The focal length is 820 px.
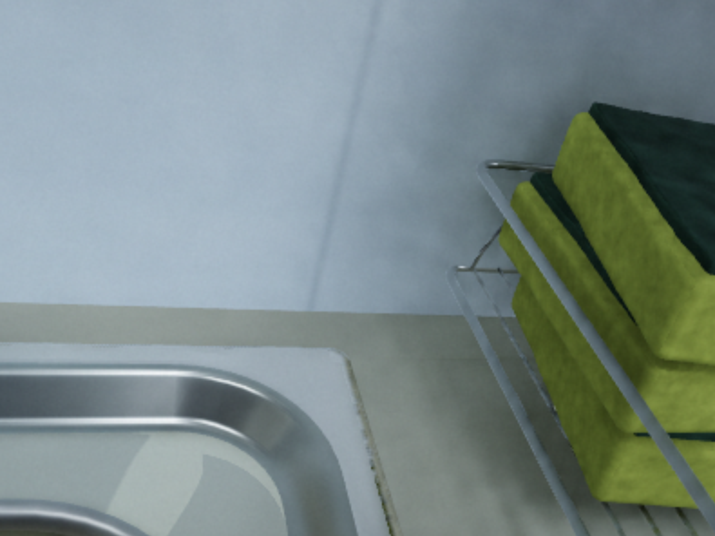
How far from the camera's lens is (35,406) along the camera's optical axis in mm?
269

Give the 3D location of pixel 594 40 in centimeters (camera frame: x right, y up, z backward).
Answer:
(8.3, 8.0, -28.6)

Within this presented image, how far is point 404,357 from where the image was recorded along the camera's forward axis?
1.047 feet

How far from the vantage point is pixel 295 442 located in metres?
0.27

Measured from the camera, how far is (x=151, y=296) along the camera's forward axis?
1.017 feet

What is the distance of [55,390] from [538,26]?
0.666 ft

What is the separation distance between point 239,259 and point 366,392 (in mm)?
69

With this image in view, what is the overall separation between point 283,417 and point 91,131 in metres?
0.11

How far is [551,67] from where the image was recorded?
28.9 centimetres

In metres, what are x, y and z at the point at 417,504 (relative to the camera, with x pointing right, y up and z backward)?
(0.019, -0.075, -0.261)

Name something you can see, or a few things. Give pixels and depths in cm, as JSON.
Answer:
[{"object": "wire rack", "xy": [484, 343], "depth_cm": 29.4}]

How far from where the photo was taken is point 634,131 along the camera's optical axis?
24.9 centimetres

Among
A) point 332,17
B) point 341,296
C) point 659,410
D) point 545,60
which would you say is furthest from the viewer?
point 341,296

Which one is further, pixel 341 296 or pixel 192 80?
pixel 341 296

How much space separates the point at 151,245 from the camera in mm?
297

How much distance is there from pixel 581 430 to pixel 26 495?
0.553 feet

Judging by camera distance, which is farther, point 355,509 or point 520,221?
point 520,221

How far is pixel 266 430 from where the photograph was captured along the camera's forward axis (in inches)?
11.02
